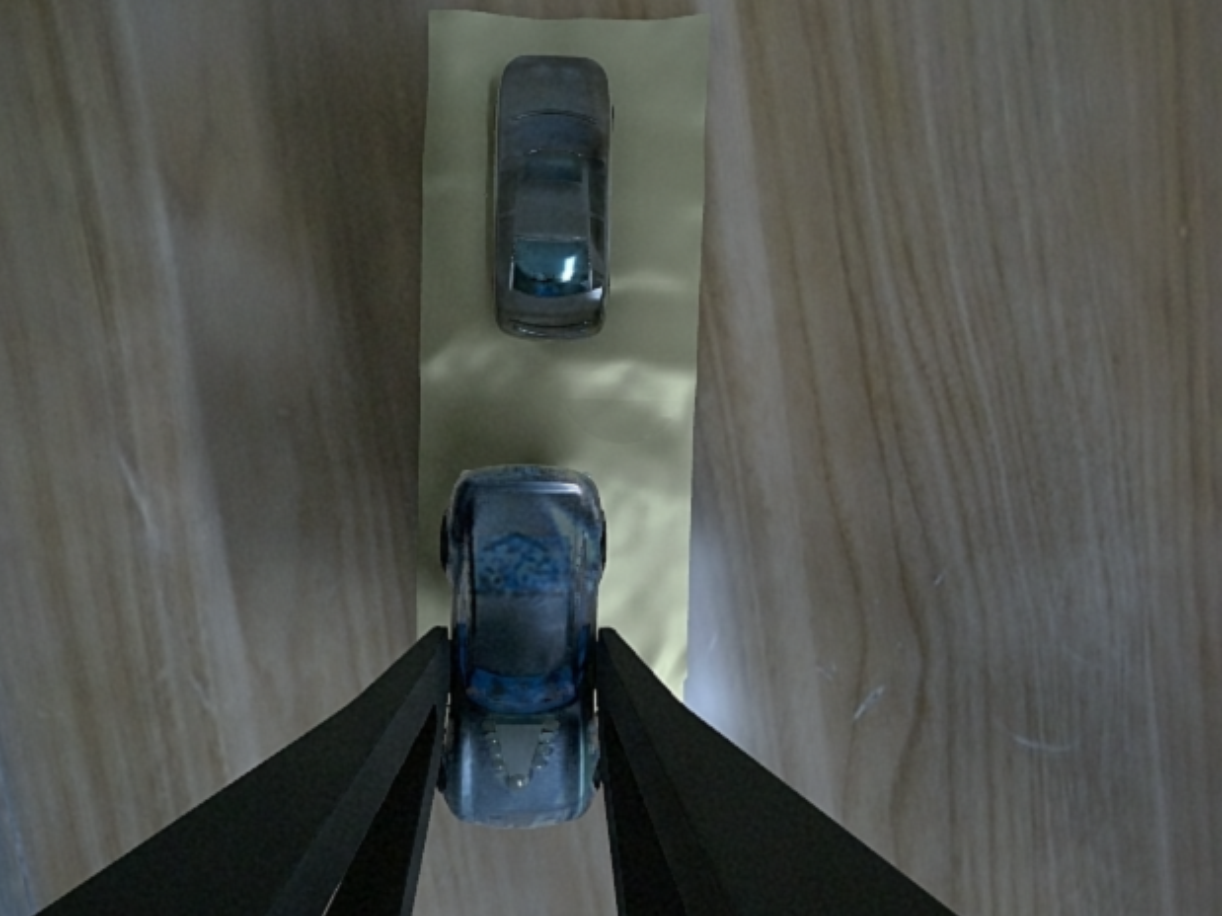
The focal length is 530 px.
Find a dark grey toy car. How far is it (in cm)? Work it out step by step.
Pixel: (549, 111)
Edge pixels: (551, 341), (554, 55)
Span in the image = sqrt((554 - 551)^2 + (341 - 55)^2) = 286 px
Actual span: about 7.1 cm
Depth = focal length * actual span / span in the image = 530 * 7.1 / 286 = 13.2 cm
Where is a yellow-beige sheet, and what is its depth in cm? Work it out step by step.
Pixel: (583, 413)
Edge pixels: (572, 420), (667, 423)
Span in the image = sqrt((667 - 572)^2 + (423 - 420)^2) = 95 px
Actual span: about 2.8 cm
Depth = focal length * actual span / span in the image = 530 * 2.8 / 95 = 15.6 cm
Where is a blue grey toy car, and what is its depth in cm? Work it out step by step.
Pixel: (545, 528)
Edge pixels: (518, 828), (524, 464)
Span in the image = sqrt((524 - 518)^2 + (828 - 464)^2) = 364 px
Actual span: about 7.4 cm
Depth = focal length * actual span / span in the image = 530 * 7.4 / 364 = 10.8 cm
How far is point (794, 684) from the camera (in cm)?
16.6
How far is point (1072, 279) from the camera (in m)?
0.16
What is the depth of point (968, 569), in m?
0.17
